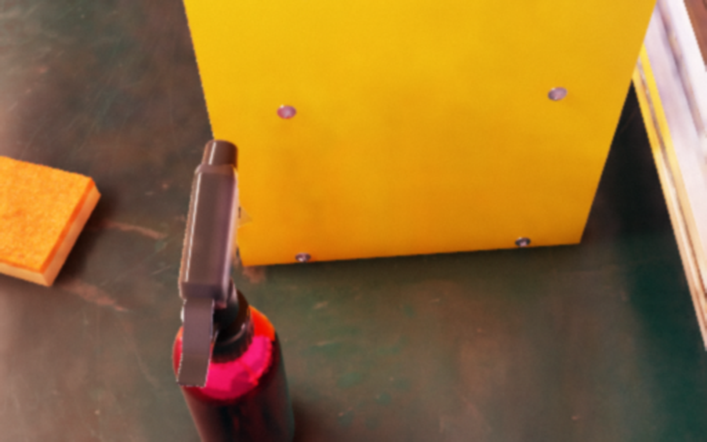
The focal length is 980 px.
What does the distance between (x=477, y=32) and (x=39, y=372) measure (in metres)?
0.302

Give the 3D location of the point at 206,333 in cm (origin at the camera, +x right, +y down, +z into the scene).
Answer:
(-5.6, 4.3, 37.6)

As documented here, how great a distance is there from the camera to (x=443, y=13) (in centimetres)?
41.5

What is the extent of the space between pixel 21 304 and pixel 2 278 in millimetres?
23

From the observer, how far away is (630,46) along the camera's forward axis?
0.440 metres

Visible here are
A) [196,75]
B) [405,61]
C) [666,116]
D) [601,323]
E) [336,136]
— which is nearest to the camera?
[405,61]

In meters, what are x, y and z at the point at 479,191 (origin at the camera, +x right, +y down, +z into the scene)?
(0.068, -0.016, 0.526)

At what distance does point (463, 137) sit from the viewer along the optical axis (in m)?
0.486

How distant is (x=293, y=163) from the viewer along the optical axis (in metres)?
0.495

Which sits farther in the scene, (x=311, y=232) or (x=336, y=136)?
(x=311, y=232)

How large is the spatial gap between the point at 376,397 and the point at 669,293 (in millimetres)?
179

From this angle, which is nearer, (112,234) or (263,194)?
(263,194)

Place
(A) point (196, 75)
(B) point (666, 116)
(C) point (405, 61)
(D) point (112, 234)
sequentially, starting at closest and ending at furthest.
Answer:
1. (C) point (405, 61)
2. (B) point (666, 116)
3. (D) point (112, 234)
4. (A) point (196, 75)

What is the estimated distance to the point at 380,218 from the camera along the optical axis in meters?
0.542

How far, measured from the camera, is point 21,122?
63.9cm

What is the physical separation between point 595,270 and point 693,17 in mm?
184

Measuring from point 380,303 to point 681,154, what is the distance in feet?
0.597

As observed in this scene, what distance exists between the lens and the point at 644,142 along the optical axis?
0.619m

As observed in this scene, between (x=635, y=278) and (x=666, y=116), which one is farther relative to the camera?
(x=635, y=278)

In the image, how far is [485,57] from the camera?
0.439 meters

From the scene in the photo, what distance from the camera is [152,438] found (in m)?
0.516

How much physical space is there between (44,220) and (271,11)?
0.773 feet

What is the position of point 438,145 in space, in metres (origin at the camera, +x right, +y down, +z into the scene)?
(0.042, -0.038, 0.491)
